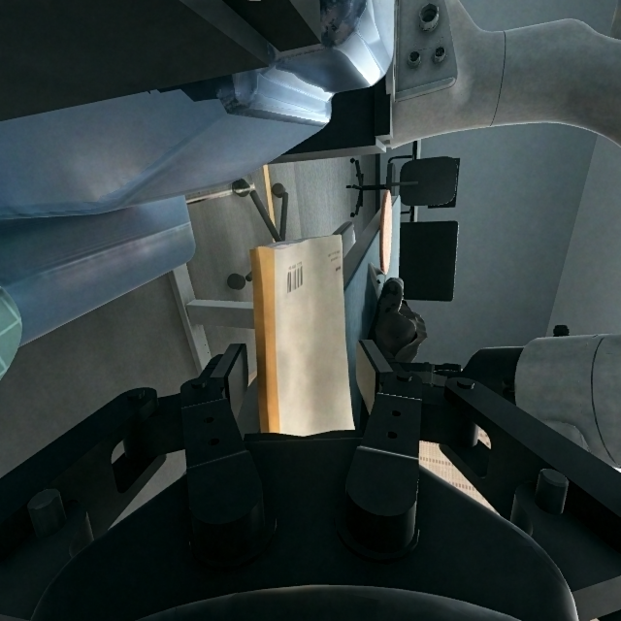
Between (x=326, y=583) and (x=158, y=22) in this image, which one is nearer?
(x=326, y=583)

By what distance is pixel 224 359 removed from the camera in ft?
0.427

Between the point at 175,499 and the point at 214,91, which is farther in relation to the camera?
the point at 214,91

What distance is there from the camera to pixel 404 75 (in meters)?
0.428

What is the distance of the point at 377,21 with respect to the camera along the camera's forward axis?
23.6 centimetres

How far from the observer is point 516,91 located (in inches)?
16.20

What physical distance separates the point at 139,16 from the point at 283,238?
5.354 feet

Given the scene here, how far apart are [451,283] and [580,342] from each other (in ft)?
5.295

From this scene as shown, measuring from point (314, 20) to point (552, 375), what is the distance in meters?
0.246

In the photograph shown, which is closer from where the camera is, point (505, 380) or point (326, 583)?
point (326, 583)

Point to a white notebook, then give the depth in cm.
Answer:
[321,381], 22.6 cm

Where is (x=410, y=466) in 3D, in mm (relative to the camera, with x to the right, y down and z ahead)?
(19, 29, 60)

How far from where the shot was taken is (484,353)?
0.921ft

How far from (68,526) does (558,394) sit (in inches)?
10.10

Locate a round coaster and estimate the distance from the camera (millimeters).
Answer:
(385,201), 549 millimeters

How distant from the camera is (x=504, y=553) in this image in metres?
0.052

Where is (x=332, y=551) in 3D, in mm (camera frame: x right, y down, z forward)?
(4, 40, 53)

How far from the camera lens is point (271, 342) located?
144mm

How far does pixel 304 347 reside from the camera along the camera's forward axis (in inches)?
7.44
